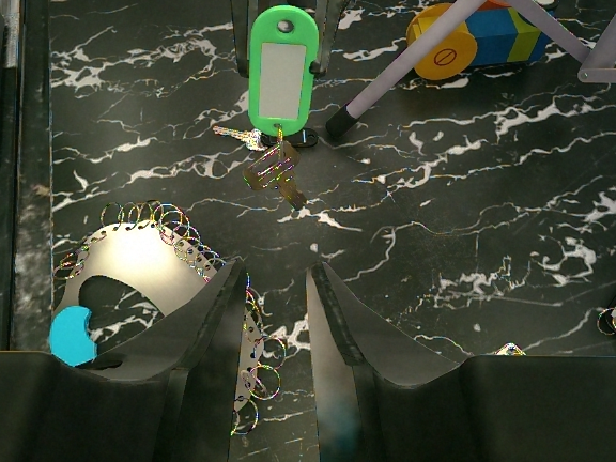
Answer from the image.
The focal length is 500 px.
Checking pixel [314, 125] against pixel [81, 318], the one with less depth is pixel [81, 318].
The distance from the camera to the ring-edged oval disc near [143, 251] comes out to 36.7 centimetres.
Measured from the camera, pixel [466, 248] is 38.1 centimetres away.
